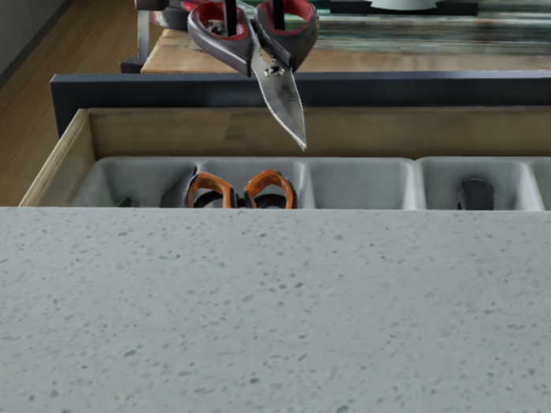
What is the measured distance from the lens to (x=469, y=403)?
397mm

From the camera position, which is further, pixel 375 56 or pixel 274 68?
pixel 375 56

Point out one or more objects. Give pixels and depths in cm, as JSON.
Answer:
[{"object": "orange handled scissors", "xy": [288, 191], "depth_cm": 77.0}, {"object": "red handled scissors", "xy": [283, 108], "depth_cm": 54.6}]

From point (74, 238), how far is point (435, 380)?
0.22 m

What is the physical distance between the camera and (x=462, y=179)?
832 millimetres

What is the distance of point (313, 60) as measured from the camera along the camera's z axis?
110.1 centimetres

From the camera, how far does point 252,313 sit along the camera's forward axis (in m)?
0.46

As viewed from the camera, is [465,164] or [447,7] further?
[447,7]

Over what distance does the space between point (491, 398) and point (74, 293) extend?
0.21 meters

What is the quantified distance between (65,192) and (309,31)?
0.886 ft

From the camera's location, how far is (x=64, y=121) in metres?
0.86

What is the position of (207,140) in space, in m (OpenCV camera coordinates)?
(-0.061, -0.060, 0.850)

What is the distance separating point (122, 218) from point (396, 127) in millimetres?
354

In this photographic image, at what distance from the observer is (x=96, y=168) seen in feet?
2.75

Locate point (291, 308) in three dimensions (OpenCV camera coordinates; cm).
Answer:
(0.8, 5.0, 46.0)

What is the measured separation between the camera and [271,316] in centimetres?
45.5

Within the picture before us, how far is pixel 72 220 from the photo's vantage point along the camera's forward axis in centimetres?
54.3

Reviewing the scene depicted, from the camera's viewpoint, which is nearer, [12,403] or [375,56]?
[12,403]
